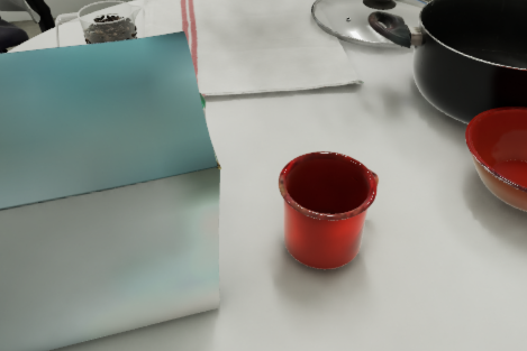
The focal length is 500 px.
Q1. Planning a pinch grasp on the red mug: how wide is it?
A1. About 8.2 cm

Q2. Judging from the image, how far is the clear measuring cup at x=116, y=8 from the red mug at x=329, y=225?
A2. About 53.8 cm

Q3. Now find how far the blue box at x=67, y=221 is from the black pot at x=517, y=58.
A3. About 71.8 cm

